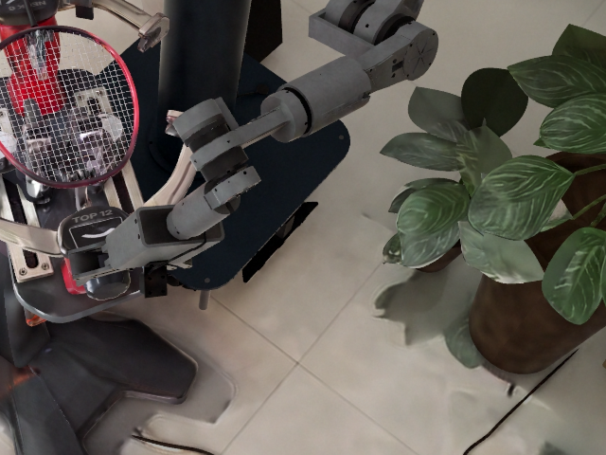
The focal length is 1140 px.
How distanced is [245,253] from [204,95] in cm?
35.0

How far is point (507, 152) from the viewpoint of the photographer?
2.303 meters

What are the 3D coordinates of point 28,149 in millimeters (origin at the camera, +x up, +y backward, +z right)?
(100, -1451, -352)

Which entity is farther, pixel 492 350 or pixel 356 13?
pixel 492 350

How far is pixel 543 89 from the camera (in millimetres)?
1767

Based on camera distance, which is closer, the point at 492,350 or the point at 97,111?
the point at 97,111

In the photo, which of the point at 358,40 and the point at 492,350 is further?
the point at 492,350

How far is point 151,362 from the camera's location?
2359 millimetres

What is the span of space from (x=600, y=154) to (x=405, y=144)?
390mm

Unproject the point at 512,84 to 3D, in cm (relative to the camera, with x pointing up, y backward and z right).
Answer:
(30.0, -240.0, 44.2)

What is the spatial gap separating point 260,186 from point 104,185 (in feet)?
2.629

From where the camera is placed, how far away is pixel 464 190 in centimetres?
231.3

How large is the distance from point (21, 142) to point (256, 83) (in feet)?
3.398

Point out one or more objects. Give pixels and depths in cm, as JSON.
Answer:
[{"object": "small potted plant", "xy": [454, 130], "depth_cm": 234.3}]

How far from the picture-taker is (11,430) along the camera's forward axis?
228.1cm

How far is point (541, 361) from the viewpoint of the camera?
2.443 meters

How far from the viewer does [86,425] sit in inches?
90.70

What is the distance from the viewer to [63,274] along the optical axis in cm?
152.5
